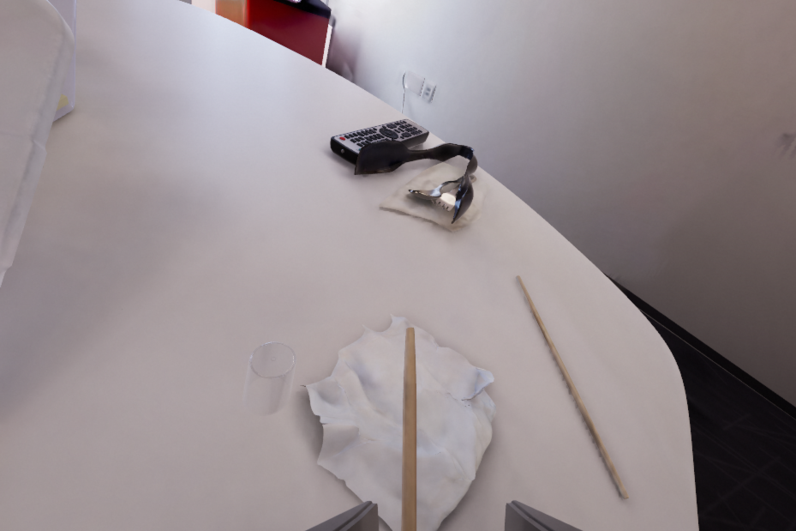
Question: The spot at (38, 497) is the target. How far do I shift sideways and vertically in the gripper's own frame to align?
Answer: left: 158 millimeters and down: 46 millimeters

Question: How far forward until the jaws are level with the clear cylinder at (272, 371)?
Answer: 88 millimeters

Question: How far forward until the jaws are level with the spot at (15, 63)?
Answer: 106 millimeters

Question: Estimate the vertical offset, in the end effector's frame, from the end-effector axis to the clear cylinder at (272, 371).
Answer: down: 17 millimeters

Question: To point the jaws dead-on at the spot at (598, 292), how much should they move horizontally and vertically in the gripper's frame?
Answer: right: 203 millimeters and down: 70 millimeters

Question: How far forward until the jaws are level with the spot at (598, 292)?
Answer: 352 millimeters

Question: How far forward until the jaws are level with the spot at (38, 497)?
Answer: 46 millimeters

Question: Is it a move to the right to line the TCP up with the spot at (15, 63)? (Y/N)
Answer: N

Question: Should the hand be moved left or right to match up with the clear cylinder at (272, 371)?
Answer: left

